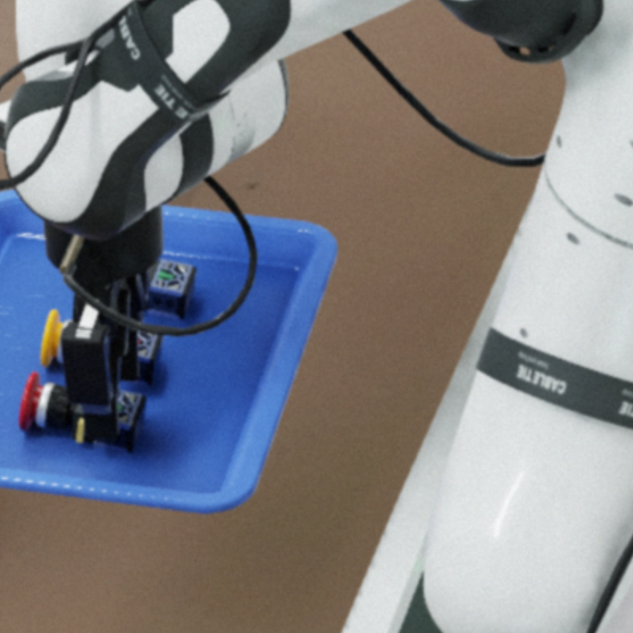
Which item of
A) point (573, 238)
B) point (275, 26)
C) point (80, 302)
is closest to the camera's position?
point (573, 238)

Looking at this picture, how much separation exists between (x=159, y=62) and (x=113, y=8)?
0.16 metres

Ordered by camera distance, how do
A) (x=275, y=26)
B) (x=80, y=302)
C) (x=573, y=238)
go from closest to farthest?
1. (x=573, y=238)
2. (x=275, y=26)
3. (x=80, y=302)

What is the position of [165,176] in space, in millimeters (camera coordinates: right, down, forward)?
(-86, -79, 1808)

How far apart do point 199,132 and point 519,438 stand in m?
0.32

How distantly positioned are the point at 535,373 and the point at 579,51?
170mm

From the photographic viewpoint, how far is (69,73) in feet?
5.86

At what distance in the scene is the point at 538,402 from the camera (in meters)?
1.60

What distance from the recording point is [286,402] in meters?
2.09

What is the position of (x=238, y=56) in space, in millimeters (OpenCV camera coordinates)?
(-41, -138, 1685)

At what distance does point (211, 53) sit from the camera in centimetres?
169.4

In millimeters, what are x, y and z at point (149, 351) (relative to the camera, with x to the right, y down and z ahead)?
(-111, 23, 2127)

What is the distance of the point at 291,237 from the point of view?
88.67 inches

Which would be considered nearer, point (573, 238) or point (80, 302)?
point (573, 238)

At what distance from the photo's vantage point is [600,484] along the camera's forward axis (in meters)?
1.60

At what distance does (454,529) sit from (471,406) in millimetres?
66

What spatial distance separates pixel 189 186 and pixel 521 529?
1.164 feet

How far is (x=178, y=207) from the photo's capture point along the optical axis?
227.4 centimetres

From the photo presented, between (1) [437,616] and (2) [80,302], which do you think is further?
(2) [80,302]

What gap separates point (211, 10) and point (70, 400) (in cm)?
39.8

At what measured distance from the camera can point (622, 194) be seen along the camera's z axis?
5.009ft

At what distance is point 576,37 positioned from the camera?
1.49 m
